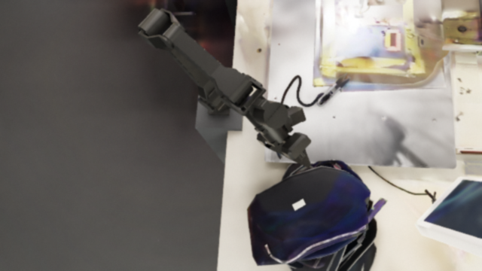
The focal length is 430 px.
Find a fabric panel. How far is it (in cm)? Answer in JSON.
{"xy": [339, 245], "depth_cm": 107.5}
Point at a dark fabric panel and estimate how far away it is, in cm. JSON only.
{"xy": [323, 260], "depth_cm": 108.3}
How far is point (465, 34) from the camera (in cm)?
122.5
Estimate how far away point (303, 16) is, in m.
1.35
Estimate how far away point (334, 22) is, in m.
1.32
